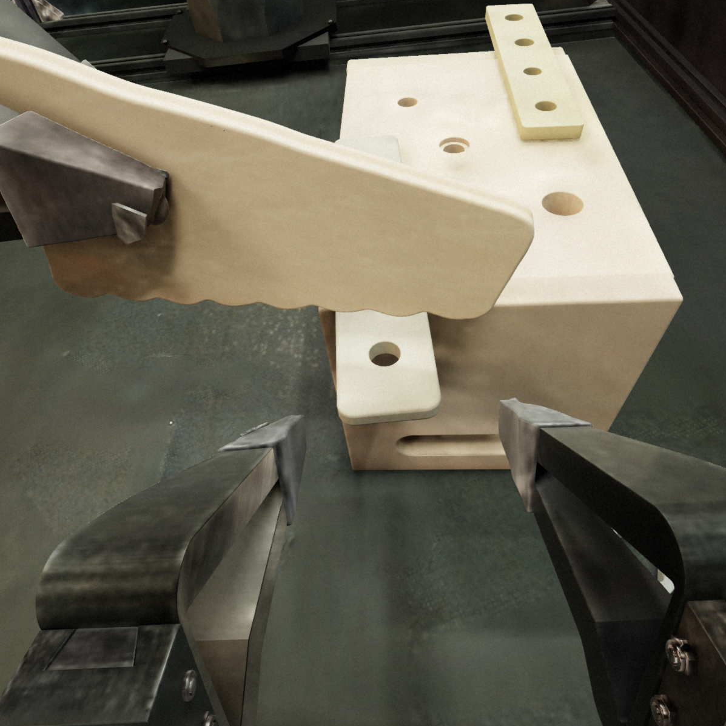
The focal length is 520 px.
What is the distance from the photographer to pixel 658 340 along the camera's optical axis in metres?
0.190

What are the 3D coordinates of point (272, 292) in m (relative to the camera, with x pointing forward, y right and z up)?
(0.146, -0.026, 0.020)

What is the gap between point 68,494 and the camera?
11.39 inches

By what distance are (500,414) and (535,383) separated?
0.268 ft

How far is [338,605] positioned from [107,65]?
658 mm

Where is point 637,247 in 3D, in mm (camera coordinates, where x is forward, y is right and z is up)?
(190, 101, 43)

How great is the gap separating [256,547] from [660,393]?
27.0cm

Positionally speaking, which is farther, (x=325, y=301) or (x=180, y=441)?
(x=180, y=441)

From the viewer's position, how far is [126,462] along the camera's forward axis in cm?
29.9

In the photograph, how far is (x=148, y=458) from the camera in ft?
0.984

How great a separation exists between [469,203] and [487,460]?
18.1 centimetres

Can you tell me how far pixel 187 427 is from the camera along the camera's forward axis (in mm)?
311

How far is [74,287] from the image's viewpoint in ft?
0.513

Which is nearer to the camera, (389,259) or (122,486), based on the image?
(389,259)

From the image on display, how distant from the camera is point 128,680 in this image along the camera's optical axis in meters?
0.063

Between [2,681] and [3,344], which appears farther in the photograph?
[3,344]

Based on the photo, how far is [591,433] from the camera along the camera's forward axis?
10.6 cm
